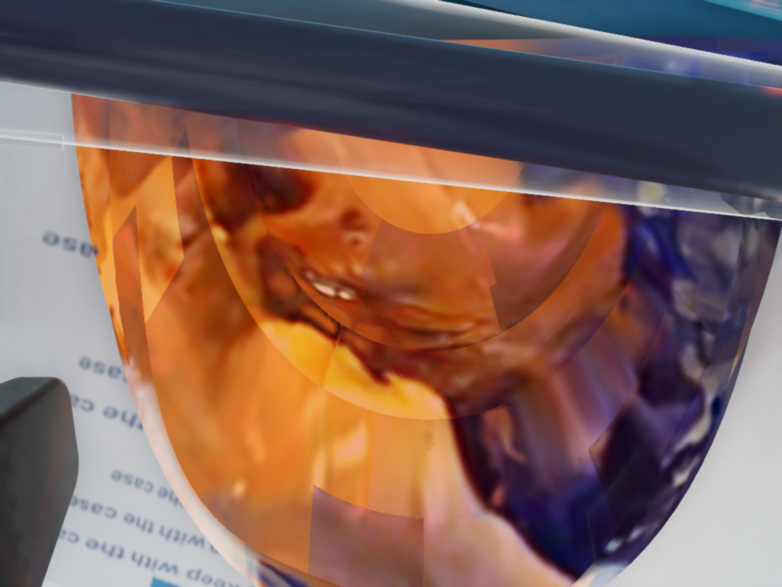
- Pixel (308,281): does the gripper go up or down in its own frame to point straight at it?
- Up.
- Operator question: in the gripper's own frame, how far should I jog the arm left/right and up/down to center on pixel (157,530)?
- 3.2 cm to the left, then 2.3 cm down.
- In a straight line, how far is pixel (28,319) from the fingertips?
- Approximately 4.7 cm.
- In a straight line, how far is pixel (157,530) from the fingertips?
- Approximately 4.2 cm.
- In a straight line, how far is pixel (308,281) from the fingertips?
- Approximately 2.0 cm.
